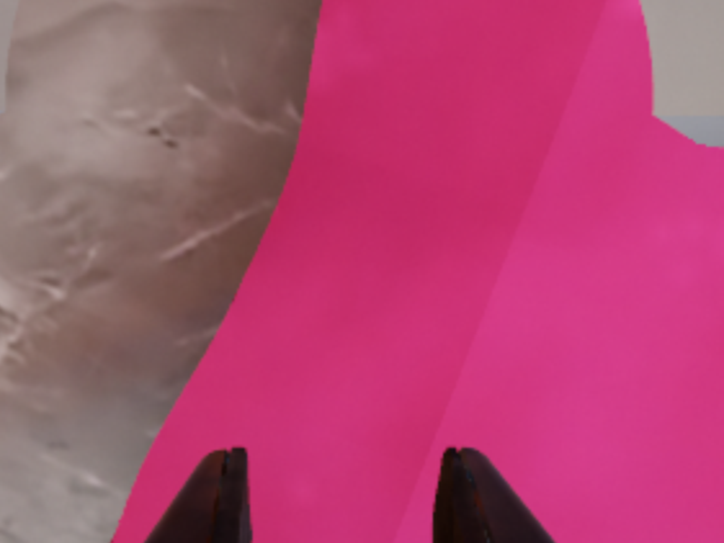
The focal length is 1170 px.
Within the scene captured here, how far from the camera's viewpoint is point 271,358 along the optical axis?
0.193 meters

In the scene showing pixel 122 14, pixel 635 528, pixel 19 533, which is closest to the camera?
pixel 635 528

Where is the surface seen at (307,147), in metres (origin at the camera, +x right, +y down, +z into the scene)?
(-0.009, -0.021, 0.202)

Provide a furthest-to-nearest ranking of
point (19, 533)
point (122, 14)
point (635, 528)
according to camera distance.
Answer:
1. point (122, 14)
2. point (19, 533)
3. point (635, 528)

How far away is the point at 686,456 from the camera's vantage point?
0.180m

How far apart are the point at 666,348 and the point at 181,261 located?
11.8 cm

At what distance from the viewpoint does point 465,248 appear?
0.188 metres

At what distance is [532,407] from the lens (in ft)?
0.596

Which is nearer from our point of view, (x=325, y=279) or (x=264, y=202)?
(x=325, y=279)

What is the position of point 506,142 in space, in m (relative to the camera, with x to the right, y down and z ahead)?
(0.023, -0.021, 0.191)

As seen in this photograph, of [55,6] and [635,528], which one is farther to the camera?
[55,6]

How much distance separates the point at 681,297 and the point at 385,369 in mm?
48

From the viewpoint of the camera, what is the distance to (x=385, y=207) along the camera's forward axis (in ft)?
0.639

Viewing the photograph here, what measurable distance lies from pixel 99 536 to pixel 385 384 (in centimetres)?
9.5

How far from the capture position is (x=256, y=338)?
194 millimetres

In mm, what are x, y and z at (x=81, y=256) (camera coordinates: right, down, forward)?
(-63, -3, 262)

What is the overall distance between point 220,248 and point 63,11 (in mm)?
69

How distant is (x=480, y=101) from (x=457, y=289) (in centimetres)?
3.2

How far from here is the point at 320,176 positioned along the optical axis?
0.656ft

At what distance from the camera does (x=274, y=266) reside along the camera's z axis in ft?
0.645

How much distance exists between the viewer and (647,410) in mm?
182

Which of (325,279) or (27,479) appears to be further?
(27,479)

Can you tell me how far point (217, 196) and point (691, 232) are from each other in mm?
115
